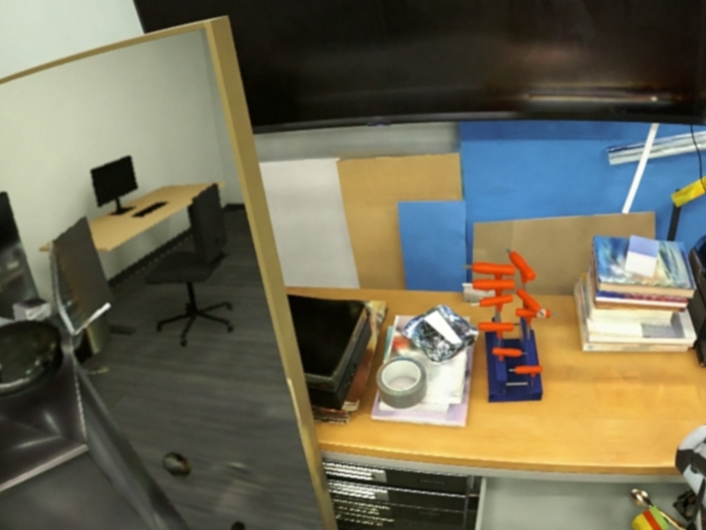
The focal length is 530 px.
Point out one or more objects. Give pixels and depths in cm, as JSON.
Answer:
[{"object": "book", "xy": [671, 269], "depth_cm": 110.8}, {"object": "drawer", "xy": [457, 502], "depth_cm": 115.5}, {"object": "silver foil bag", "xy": [458, 336], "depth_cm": 116.7}]

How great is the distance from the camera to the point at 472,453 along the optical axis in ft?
3.435

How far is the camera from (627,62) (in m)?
1.045

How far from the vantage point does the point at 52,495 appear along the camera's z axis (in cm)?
136.3

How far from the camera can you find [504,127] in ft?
4.680

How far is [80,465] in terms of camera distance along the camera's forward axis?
138.4 cm

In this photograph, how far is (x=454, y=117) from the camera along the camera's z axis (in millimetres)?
1247

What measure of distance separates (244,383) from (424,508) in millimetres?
574

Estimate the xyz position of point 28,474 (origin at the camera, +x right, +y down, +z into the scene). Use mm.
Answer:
(-953, 626, 1286)

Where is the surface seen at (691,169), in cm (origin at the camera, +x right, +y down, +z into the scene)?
(100.5, -28.2, 134.3)

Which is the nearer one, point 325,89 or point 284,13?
point 284,13

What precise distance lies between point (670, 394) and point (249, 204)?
3.288 ft

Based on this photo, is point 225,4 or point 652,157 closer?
point 225,4

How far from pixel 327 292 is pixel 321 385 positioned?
501 mm

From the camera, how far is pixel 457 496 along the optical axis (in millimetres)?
1135

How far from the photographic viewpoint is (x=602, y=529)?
0.991 m

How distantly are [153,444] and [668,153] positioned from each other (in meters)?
1.573

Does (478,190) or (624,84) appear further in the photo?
(478,190)
